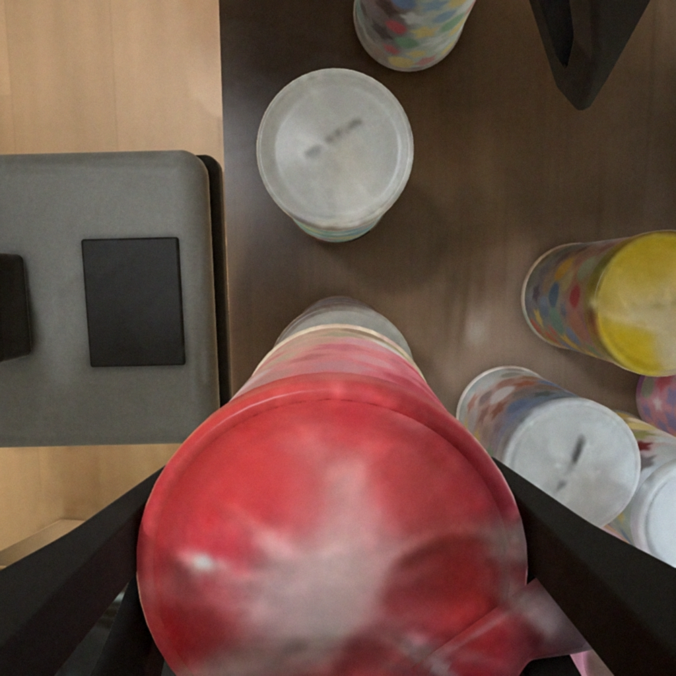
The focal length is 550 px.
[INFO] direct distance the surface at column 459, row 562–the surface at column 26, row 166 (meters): 0.95
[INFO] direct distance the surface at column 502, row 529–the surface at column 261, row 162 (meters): 0.18
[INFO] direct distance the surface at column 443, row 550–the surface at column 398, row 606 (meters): 0.01
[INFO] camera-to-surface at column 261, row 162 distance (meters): 0.22
